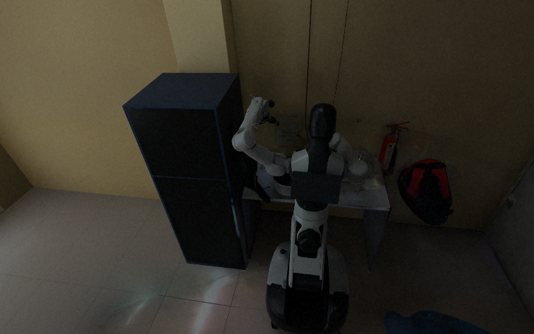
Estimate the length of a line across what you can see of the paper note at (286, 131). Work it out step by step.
Real size ≈ 19.7 cm
Endpoints: (276, 131), (298, 131)
Size in the image = 298 - 276 = 22 px
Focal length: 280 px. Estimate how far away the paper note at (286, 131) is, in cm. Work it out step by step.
Distance from the camera = focal length × real size / size in the image = 280 × 19.7 / 22 = 250.7 cm
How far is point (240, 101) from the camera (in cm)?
203.7
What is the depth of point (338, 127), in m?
2.355
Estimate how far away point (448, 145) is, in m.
2.287
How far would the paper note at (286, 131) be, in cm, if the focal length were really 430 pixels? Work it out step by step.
Distance from the camera = focal length × real size / size in the image = 430 × 19.7 / 22 = 385.0 cm
